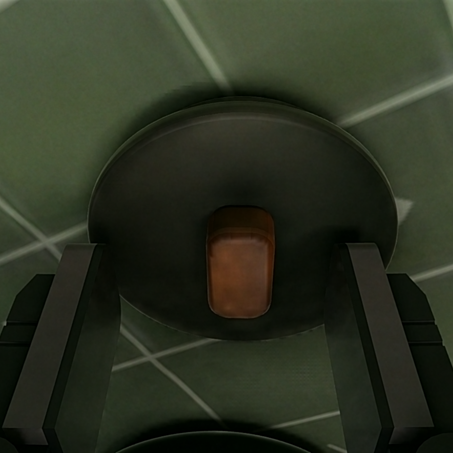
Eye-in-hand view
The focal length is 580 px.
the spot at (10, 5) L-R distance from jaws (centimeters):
left by 3
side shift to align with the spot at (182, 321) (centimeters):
left by 1
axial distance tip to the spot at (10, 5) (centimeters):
3
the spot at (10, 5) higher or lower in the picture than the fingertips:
higher
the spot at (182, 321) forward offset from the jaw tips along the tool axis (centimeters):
1
